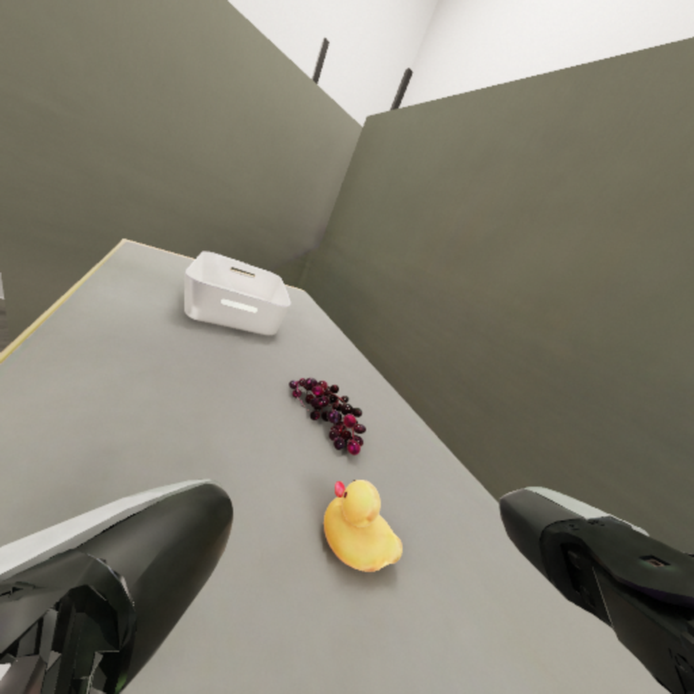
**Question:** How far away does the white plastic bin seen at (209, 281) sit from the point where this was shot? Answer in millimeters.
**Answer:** 696mm

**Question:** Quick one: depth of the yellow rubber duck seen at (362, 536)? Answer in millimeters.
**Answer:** 232mm

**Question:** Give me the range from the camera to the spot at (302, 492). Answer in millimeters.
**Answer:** 278mm

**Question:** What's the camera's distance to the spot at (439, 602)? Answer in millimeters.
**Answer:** 239mm

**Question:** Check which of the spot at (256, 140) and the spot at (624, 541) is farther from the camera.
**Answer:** the spot at (256, 140)

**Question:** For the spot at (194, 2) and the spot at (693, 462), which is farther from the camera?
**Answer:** the spot at (194, 2)

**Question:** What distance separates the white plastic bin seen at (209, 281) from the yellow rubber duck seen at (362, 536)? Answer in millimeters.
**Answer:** 731mm

